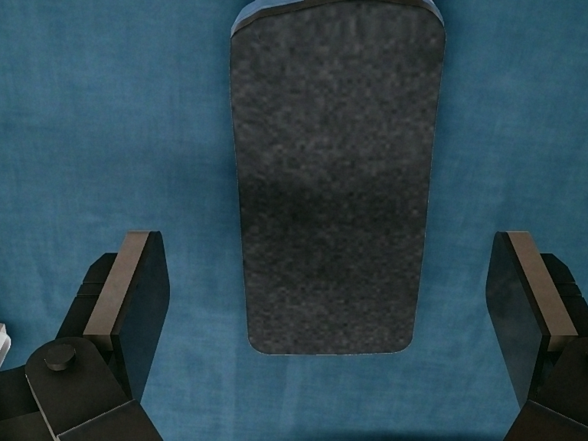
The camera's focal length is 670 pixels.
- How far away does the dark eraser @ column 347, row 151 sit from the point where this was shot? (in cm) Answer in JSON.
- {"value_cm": 17.8}
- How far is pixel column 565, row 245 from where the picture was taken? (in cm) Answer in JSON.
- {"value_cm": 22.0}
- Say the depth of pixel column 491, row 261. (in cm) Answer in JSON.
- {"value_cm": 15.6}
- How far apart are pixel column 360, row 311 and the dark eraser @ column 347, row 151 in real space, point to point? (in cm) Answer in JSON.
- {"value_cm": 5.6}
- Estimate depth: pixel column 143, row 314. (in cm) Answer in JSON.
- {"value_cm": 14.1}
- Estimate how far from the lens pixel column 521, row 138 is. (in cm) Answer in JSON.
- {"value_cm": 20.0}
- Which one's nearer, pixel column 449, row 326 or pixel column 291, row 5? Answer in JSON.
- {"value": "pixel column 291, row 5"}
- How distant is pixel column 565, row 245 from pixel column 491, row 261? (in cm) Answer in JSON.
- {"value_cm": 7.8}
